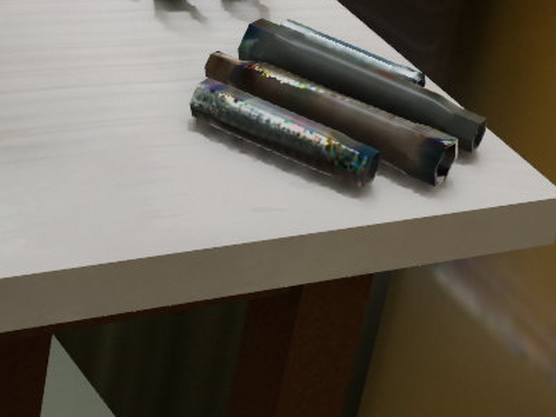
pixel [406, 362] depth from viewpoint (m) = 1.48
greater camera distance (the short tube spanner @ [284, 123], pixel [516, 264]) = pixel [516, 264]
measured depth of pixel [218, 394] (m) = 1.71
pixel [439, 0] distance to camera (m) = 1.37
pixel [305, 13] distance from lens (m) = 0.99
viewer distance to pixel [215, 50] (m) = 0.93
